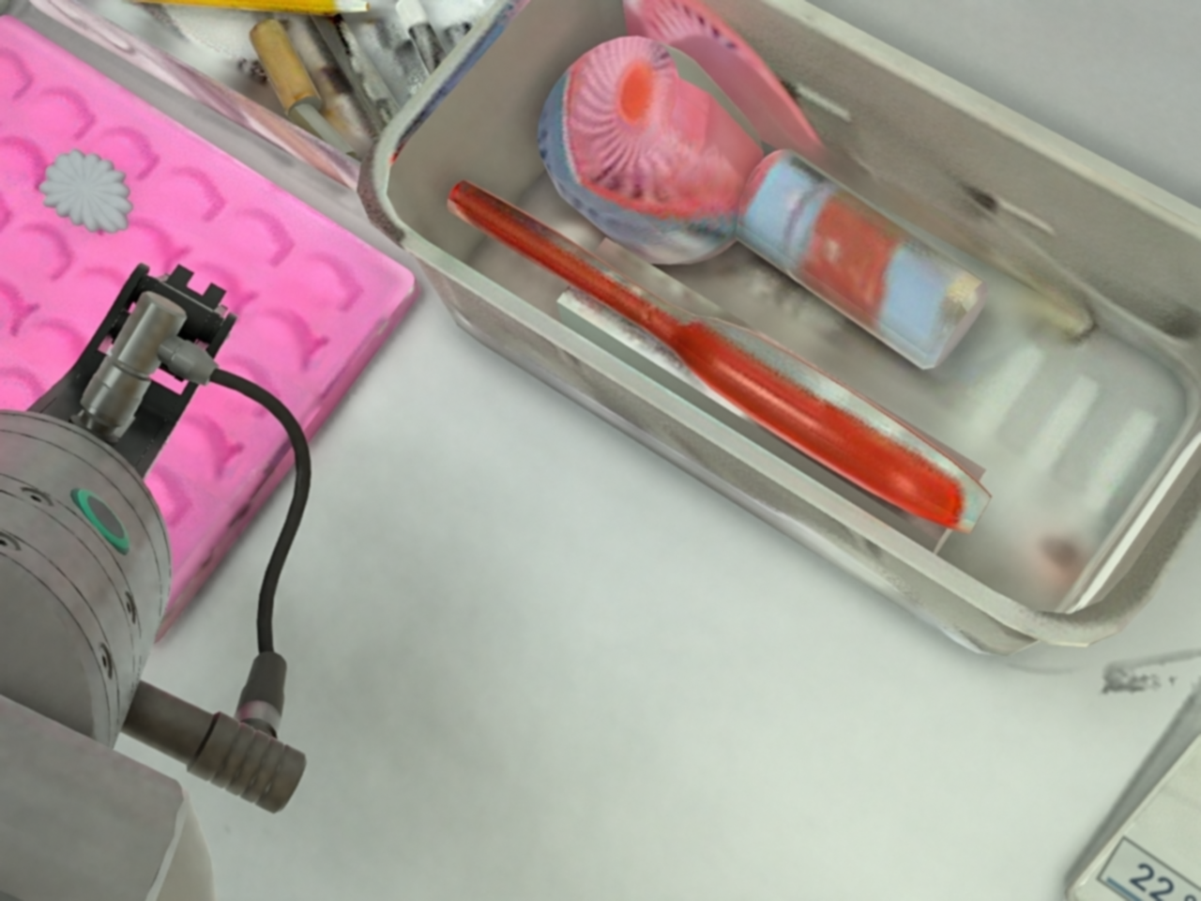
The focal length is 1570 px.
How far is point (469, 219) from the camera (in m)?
0.484
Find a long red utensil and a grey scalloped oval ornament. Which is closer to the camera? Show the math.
Long red utensil: pixel (793, 383), depth ≈ 44.1 cm
Grey scalloped oval ornament: pixel (98, 200), depth ≈ 54.0 cm
Depths: 44.1 < 54.0
Closer: long red utensil
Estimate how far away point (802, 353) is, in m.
0.514
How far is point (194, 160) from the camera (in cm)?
54.6
